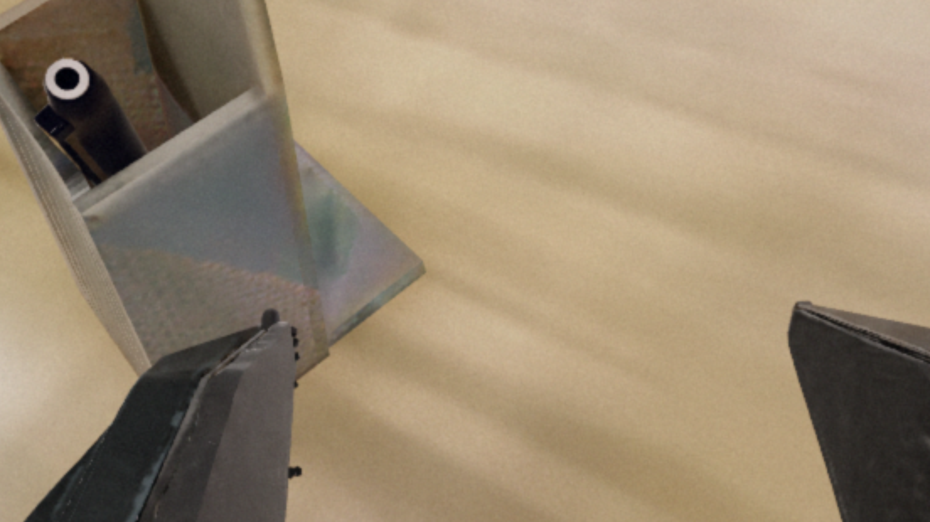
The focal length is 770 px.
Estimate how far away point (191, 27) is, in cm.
18.7
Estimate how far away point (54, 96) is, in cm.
13.1
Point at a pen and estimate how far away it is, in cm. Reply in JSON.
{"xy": [86, 115], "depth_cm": 13.6}
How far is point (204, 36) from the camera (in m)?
0.182
